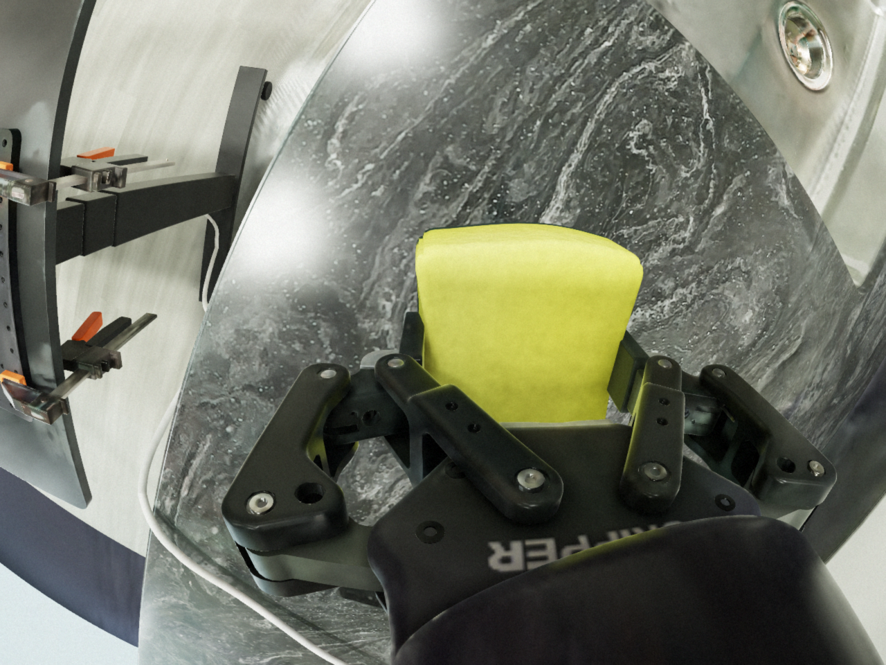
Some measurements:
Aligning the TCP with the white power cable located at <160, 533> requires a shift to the left.
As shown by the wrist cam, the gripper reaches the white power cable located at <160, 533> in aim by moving down.
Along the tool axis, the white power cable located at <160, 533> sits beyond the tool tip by 2.0cm.
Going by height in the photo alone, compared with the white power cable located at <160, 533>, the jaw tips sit higher.
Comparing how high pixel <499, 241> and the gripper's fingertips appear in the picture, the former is higher.
